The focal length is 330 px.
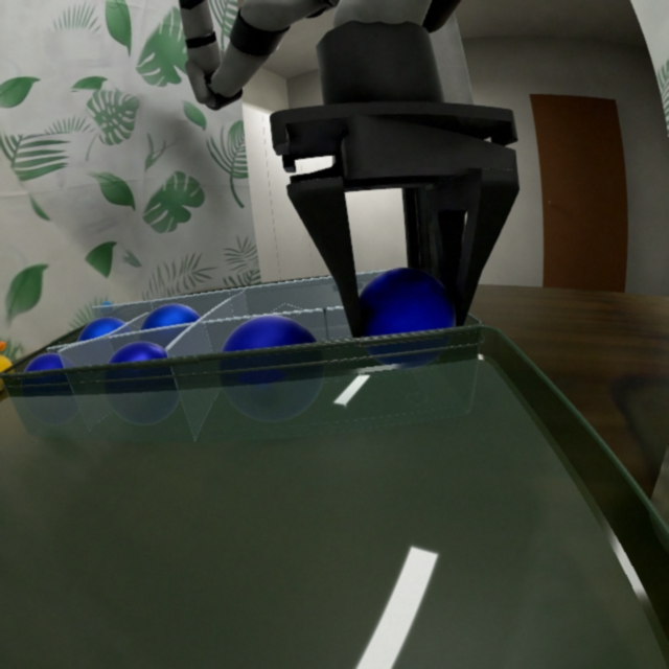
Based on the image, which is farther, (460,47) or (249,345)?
(460,47)

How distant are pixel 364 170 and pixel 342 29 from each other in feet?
0.23

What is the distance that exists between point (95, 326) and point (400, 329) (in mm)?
221

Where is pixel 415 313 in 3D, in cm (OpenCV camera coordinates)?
(3.5, -0.9, 13.9)

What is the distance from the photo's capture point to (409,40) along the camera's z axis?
0.10m

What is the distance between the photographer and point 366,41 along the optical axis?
3.83 inches

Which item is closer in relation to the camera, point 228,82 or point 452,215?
point 452,215

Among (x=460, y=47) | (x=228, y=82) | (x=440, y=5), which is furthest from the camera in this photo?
(x=228, y=82)

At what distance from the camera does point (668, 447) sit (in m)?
0.07

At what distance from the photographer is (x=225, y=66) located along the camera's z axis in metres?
0.44

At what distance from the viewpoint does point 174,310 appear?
222 millimetres

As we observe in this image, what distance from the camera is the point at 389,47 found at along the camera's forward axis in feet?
0.32

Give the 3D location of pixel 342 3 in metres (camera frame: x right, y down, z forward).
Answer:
(0.003, -0.142, 0.093)

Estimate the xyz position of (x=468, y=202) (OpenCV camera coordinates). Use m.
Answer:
(0.057, -0.056, 0.125)

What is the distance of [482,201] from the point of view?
4.56 inches

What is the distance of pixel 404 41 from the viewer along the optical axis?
97 mm

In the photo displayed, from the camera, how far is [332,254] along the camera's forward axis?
0.13 metres

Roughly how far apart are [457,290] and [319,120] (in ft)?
0.32

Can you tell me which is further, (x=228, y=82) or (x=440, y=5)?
(x=228, y=82)

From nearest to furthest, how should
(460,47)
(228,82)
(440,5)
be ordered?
1. (440,5)
2. (460,47)
3. (228,82)

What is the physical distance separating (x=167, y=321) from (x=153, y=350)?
5.3 centimetres

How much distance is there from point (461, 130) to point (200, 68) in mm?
679

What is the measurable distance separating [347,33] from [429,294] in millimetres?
120
